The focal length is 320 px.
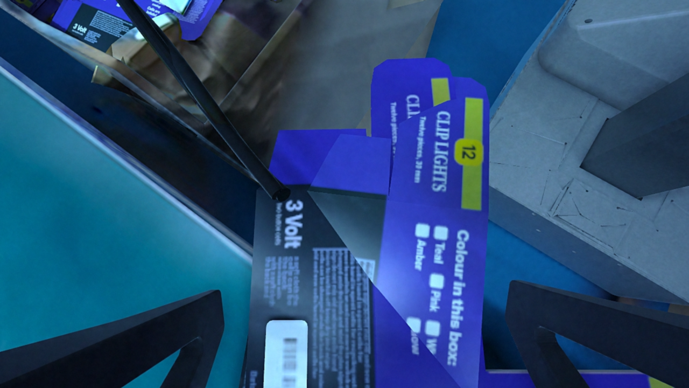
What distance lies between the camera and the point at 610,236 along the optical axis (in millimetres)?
586

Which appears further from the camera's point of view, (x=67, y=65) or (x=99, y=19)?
(x=67, y=65)

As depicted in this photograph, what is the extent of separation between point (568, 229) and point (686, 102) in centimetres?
25.4

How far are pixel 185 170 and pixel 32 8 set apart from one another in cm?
59.8

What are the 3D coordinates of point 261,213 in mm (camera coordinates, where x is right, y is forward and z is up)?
(-30, 114, -7)

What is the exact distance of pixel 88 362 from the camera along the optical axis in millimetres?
49

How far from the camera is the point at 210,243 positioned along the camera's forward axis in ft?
0.406

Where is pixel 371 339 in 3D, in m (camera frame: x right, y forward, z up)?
(0.009, 0.103, -0.047)

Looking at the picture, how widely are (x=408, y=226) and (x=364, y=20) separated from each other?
32.5cm

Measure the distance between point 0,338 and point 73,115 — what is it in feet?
0.324

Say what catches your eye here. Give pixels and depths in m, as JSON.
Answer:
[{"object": "bag", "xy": [195, 81], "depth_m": 0.087}, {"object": "flat purple box", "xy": [437, 229], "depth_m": 0.108}]

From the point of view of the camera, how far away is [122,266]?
0.124 meters

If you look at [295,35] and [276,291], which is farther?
[295,35]

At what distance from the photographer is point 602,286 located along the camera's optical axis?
2.384 ft

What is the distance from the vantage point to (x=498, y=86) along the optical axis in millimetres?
931

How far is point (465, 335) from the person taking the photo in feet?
0.333

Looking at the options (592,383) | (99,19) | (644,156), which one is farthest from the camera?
(644,156)

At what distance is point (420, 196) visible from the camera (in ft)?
0.366
